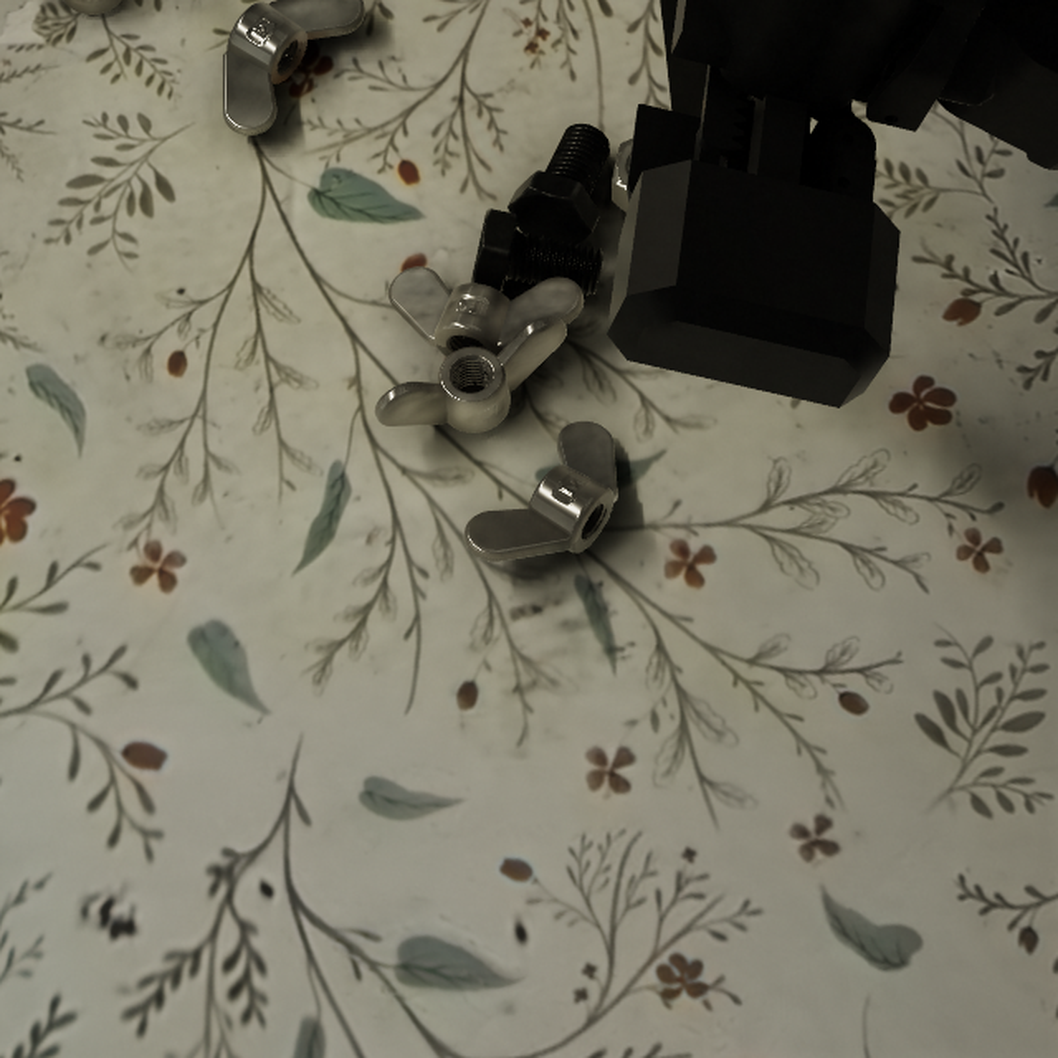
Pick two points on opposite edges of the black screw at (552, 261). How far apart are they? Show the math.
Real size ≈ 3.4 cm
Edges: (479, 246), (599, 272)
Apparent size = sqrt((599 - 479)^2 + (272 - 246)^2) = 123 px
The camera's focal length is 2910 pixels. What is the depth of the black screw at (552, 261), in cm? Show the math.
Depth = focal length * real size / apparent size = 2910 * 3.4 / 123 = 80.4 cm
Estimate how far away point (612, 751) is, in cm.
74.5
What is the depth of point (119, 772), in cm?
74.8
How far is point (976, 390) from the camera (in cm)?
78.9
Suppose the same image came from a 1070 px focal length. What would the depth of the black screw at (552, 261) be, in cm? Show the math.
Depth = focal length * real size / apparent size = 1070 * 3.4 / 123 = 29.6 cm
